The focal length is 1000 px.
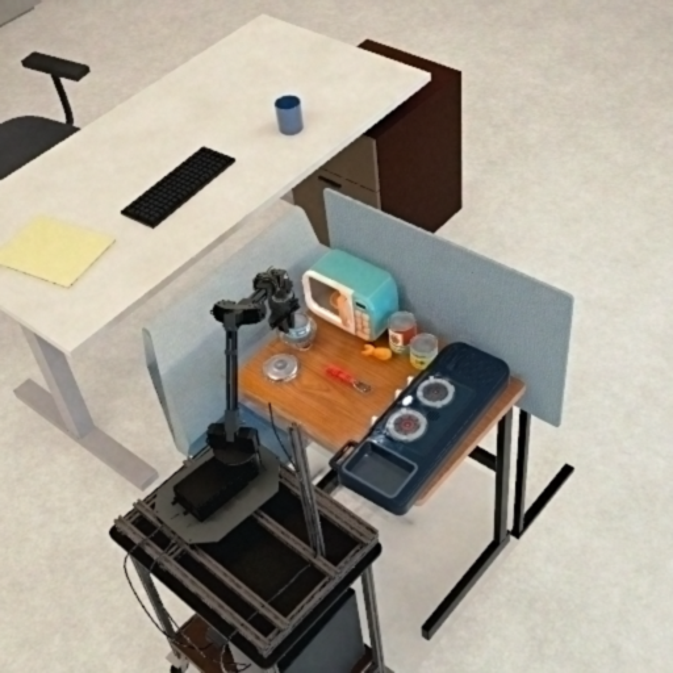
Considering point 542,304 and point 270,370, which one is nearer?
point 542,304

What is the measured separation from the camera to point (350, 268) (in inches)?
95.36

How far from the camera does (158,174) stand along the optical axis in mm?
2971

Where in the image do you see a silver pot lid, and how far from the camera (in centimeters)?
(289, 363), 241.3 centimeters

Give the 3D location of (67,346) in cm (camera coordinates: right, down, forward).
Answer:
(-67.2, 2.5, 250.1)

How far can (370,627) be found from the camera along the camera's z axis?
2.310 meters

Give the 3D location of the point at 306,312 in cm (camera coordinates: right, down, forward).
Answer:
(-7.5, -6.2, 254.8)

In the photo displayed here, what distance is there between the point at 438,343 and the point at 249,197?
30.36 inches

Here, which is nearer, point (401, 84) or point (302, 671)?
point (302, 671)

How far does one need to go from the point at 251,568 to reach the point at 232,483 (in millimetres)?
181

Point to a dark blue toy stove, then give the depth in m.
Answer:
(375, 473), 2.166 m

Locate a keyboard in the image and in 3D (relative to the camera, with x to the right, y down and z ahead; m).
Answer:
(208,159), at (-0.380, -0.524, 2.964)

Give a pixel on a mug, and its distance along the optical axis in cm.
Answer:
(284,113), 298.4 cm

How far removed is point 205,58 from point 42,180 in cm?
76.5

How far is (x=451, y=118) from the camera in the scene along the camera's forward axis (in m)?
3.506

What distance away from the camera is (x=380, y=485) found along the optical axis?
7.033 ft

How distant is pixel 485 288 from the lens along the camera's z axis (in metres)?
2.222

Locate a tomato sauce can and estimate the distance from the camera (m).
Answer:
(396, 322), 2.386 m

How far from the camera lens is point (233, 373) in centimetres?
205.5

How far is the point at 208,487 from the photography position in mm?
2098

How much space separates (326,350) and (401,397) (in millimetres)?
272

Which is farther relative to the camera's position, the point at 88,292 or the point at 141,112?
the point at 141,112
